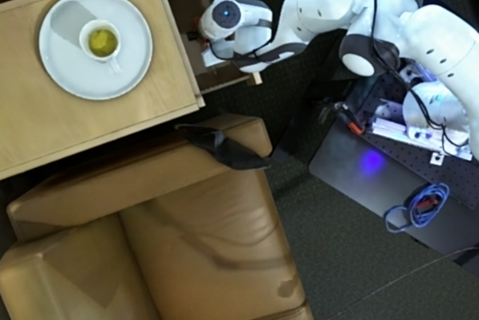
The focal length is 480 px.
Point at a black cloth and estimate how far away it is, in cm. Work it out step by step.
Pixel: (217, 141)
Edge pixels: (183, 124), (258, 169)
Size in the image = sqrt((258 - 183)**2 + (169 - 124)**2) = 87 px
Real size ~ 24.1 cm
Distance = focal length * real size / size in the image = 480 * 24.1 / 87 = 133.0 cm
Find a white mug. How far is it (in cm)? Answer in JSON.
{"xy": [83, 33], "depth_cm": 109.6}
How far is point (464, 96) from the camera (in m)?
0.924
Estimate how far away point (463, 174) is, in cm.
137.6
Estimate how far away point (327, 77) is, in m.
2.010
